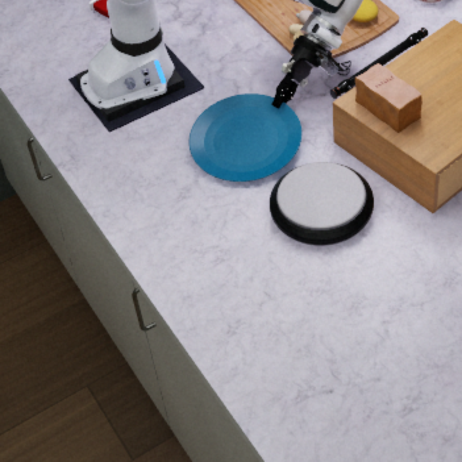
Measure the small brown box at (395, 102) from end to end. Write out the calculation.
Physical span: about 16.2 cm
Endpoints: (358, 75), (419, 119)
Apparent span = sqrt((419 - 358)^2 + (119 - 75)^2) = 75 px
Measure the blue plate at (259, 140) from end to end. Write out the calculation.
Physical span: about 25.6 cm
Endpoints: (189, 137), (301, 137)
Apparent span = 301 - 189 = 112 px
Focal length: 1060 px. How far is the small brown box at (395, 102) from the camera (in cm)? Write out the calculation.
Distance from the camera = focal length * physical span / apparent span = 1060 * 16.2 / 75 = 229.0 cm
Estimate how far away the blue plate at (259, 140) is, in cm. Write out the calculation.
Distance from the camera = focal length * physical span / apparent span = 1060 * 25.6 / 112 = 242.3 cm
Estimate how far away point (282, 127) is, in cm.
243.9
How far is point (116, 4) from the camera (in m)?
2.342
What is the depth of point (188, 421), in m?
2.529
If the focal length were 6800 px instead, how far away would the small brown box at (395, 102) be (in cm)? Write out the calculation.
Distance from the camera = focal length * physical span / apparent span = 6800 * 16.2 / 75 = 1468.8 cm
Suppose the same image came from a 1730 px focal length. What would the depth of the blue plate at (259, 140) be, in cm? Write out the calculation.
Distance from the camera = focal length * physical span / apparent span = 1730 * 25.6 / 112 = 395.4 cm
